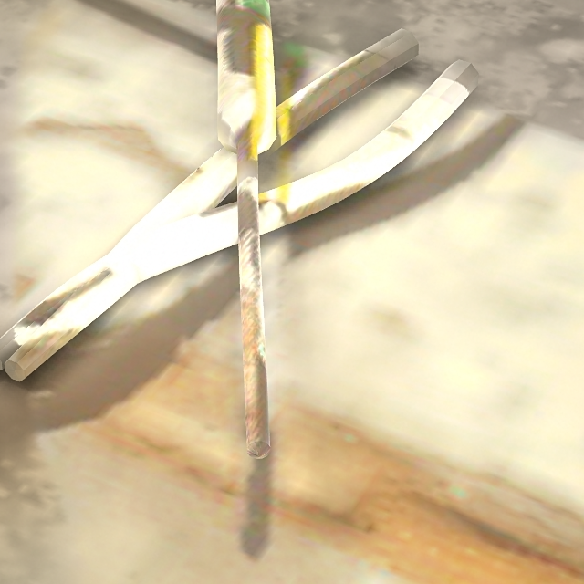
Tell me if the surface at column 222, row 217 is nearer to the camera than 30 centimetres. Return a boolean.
false
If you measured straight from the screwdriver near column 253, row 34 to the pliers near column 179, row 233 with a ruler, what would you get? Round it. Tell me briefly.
8 centimetres
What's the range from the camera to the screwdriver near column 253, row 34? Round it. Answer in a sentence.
It's 52 centimetres away.
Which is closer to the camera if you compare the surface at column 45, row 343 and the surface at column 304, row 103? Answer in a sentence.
It's the surface at column 45, row 343.
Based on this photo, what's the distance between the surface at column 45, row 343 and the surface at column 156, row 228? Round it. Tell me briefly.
Estimated: 5 centimetres.
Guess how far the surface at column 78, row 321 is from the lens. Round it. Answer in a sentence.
Its depth is about 45 centimetres.
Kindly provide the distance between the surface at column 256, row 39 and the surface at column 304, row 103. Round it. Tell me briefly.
About 2 centimetres.
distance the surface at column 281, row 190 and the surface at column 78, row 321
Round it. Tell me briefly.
Estimated: 7 centimetres.
